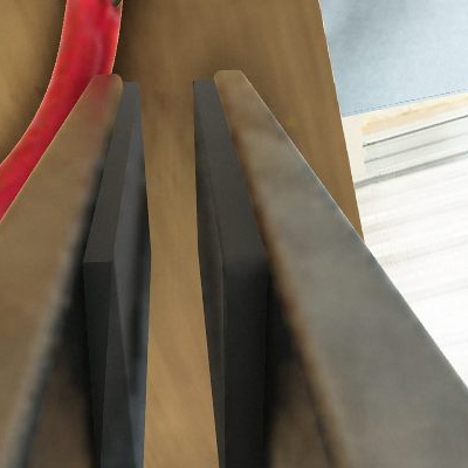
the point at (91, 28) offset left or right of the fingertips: 1.1 cm left.
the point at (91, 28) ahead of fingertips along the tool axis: 0.9 cm.
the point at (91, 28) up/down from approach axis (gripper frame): 2.0 cm up.
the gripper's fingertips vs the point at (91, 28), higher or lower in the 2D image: Lower.
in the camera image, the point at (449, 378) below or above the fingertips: Below.
